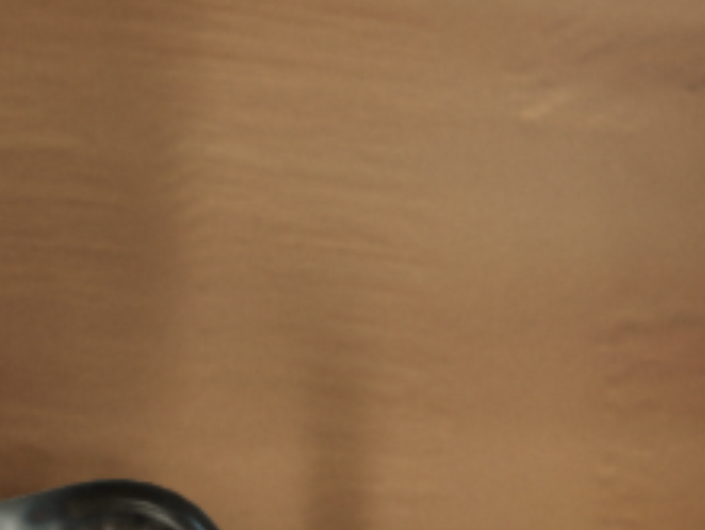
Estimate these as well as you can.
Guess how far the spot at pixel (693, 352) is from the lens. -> Somewhere near 282 millimeters.
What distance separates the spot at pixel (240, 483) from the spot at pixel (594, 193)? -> My estimate is 68 millimeters.
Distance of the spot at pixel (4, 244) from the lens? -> About 282 millimeters.
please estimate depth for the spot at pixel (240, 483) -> Depth: 280 millimeters.
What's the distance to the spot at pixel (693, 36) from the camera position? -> 286 millimeters, roughly.
